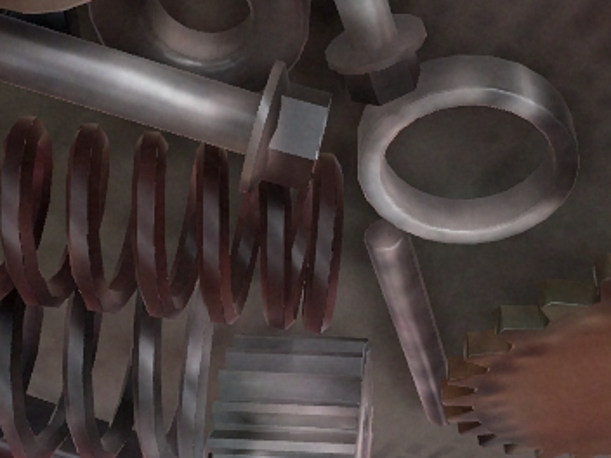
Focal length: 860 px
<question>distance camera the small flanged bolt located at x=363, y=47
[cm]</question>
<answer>7.6cm.</answer>
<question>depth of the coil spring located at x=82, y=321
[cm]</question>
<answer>9.7cm.</answer>
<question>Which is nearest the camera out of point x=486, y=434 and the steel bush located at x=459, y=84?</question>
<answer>The steel bush located at x=459, y=84.</answer>
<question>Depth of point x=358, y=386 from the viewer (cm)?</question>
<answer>10.3cm.</answer>
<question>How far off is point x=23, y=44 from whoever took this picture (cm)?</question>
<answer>7.5cm.</answer>
